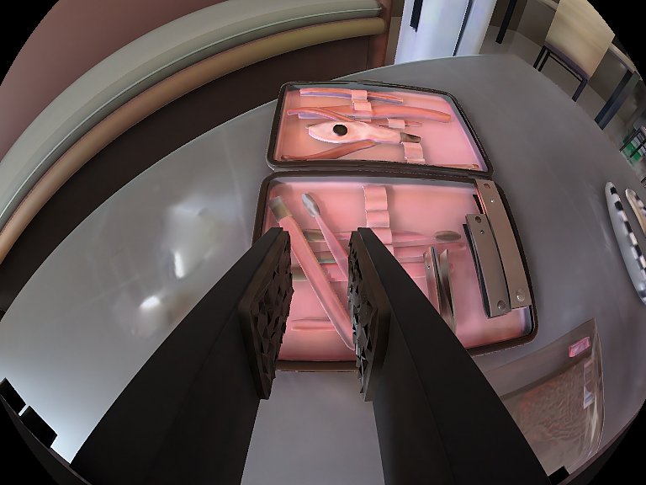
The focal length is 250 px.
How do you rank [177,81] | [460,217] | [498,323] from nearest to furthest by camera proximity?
[498,323] < [460,217] < [177,81]

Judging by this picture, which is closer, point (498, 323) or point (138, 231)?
point (498, 323)

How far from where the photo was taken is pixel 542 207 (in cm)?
13.6

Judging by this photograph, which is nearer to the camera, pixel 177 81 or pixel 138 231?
pixel 138 231

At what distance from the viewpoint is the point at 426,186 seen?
5.28 inches

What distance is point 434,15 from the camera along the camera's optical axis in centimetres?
38.8

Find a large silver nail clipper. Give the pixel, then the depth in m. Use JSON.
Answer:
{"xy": [515, 279], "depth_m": 0.099}

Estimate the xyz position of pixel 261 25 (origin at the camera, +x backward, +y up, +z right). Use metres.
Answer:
(-0.464, 0.576, -0.164)

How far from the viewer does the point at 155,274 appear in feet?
0.392

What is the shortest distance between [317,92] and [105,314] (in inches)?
8.68

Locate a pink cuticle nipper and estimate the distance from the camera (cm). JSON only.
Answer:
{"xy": [340, 127], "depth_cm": 14.8}

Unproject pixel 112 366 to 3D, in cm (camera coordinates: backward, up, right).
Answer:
(-9.5, -7.3, -12.4)

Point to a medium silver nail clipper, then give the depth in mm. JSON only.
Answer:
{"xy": [484, 263], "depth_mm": 106}

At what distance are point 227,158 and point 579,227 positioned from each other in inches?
11.39

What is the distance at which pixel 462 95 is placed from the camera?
0.192m

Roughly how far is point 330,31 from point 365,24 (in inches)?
5.61

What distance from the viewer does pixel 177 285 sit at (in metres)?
0.117

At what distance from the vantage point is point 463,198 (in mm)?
134

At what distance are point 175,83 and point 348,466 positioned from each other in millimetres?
724

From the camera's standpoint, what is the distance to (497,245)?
10.8 cm
